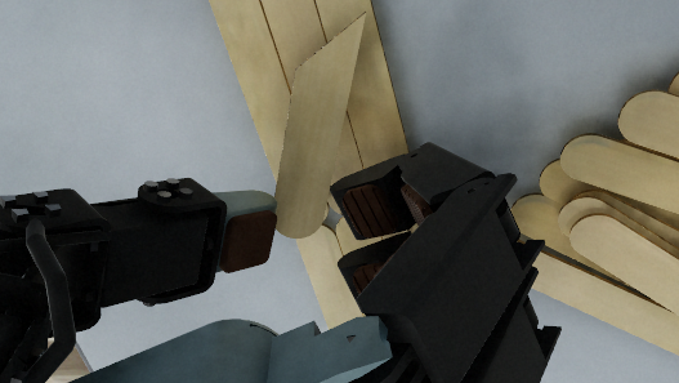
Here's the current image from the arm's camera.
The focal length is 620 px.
From the look of it, the cut wooden popsicle stick at [312, 169] is 20 cm from the camera.
From the look of it, point [474, 152] is 22 cm from the camera.
From the look of it, point [349, 279] is 21 cm from the camera.
From the look of it, point [617, 280] is 22 cm from the camera.
From the look of it, point [562, 150] is 20 cm from the camera.
From the look of it, point [74, 147] is 25 cm from the camera.
Point [54, 317] has a depth from the camera of 12 cm.
